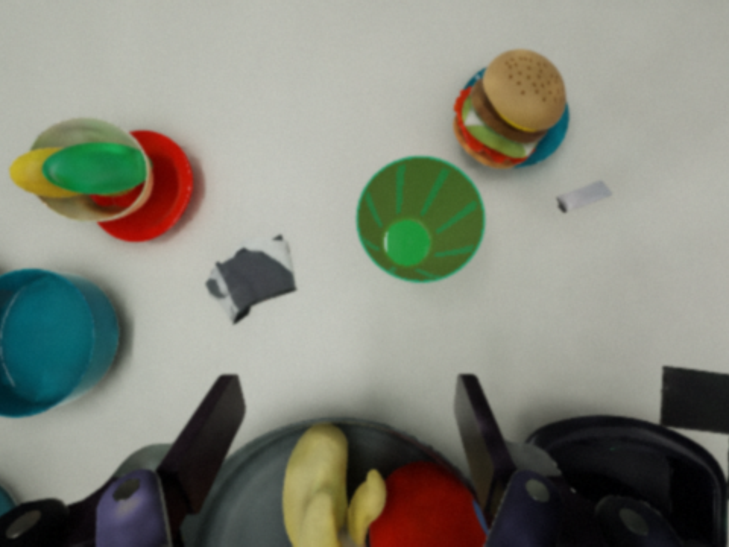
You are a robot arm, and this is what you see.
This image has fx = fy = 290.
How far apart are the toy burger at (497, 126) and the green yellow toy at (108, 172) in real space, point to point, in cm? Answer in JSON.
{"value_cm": 29.0}
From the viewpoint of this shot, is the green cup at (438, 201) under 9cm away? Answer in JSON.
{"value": false}
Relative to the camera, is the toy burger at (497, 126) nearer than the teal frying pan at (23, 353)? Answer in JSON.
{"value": true}
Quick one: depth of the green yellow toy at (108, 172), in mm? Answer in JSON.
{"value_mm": 226}
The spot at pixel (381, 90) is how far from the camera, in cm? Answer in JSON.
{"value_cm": 26.9}
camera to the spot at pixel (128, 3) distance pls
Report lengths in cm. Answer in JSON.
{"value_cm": 28.8}
